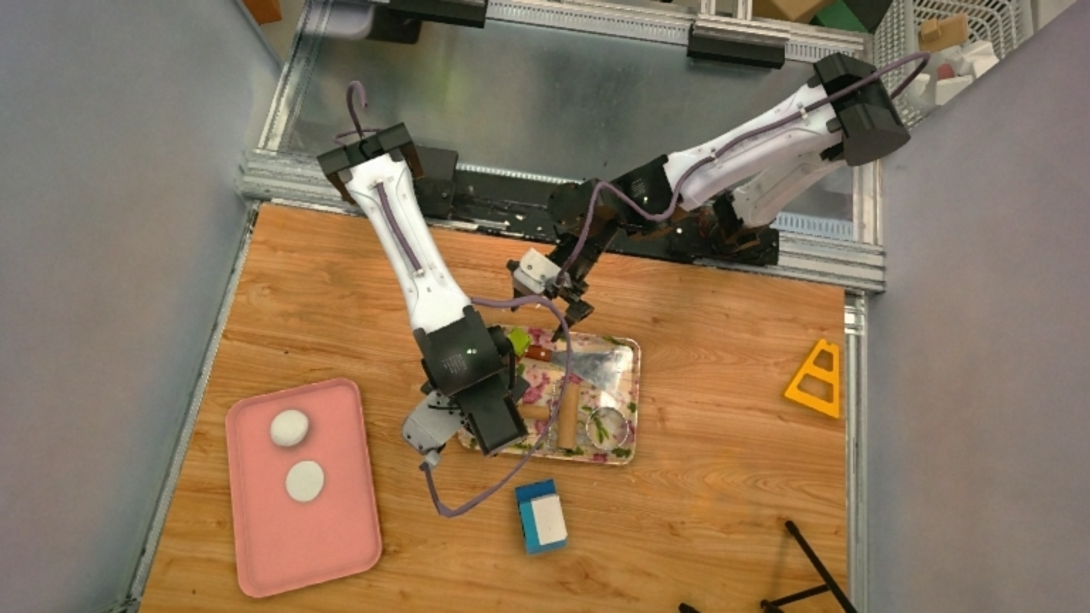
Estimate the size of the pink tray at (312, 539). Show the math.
True size ≈ 31.0 cm
Opposite edges: (285, 390), (313, 584)
Apparent size = √((313 - 285)² + (584 - 390)²) = 196 px
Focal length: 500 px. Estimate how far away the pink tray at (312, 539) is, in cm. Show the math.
Depth = focal length × true size / apparent size = 500 × 31.0 / 196 = 79.1 cm
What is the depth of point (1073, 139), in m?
0.632
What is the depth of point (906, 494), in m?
0.813
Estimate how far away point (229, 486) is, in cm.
82.2
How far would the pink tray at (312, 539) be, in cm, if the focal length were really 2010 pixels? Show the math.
Depth = focal length × true size / apparent size = 2010 × 31.0 / 196 = 317.9 cm
